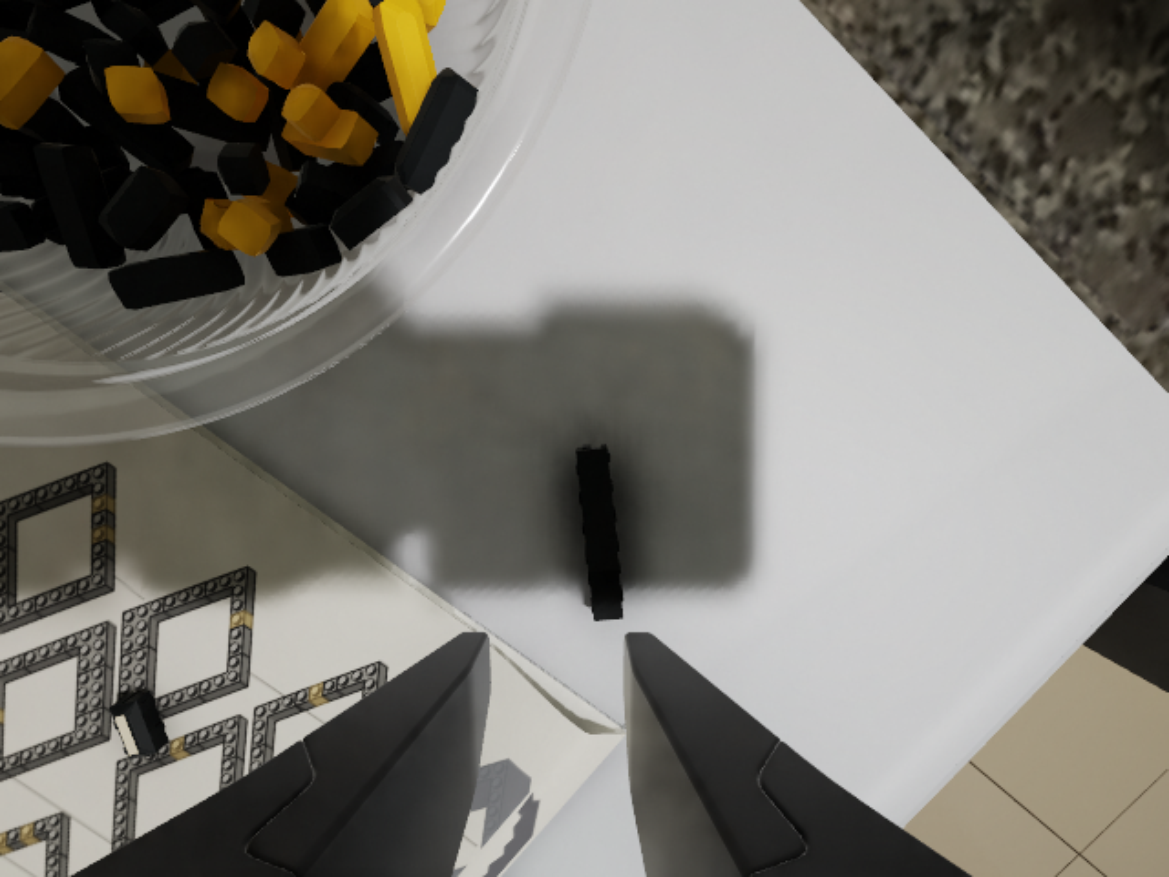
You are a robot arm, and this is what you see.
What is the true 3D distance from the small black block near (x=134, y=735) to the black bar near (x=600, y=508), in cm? That's roughly 12.5 centimetres.
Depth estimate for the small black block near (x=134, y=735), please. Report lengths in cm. 14.4 centimetres, roughly.
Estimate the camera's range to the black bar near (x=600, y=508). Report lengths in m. It's about 0.133 metres away.
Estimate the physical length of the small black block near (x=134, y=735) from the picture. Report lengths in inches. I make the small black block near (x=134, y=735) about 0.6 inches.
